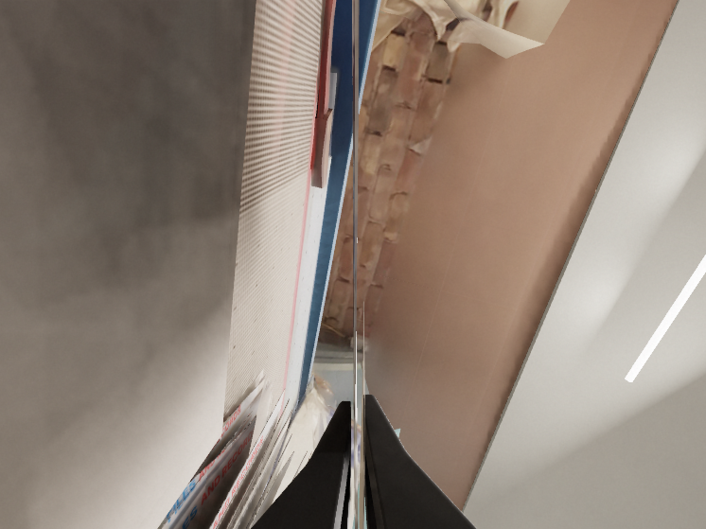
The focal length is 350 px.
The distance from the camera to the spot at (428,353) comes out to 5.9 feet.
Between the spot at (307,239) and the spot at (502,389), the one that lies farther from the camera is the spot at (502,389).
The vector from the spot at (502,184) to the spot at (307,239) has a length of 3.7 feet.
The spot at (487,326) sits 5.5 feet from the camera.
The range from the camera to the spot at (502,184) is 4.8 feet.
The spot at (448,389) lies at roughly 6.0 feet from the camera.
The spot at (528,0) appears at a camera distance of 2.8 feet.
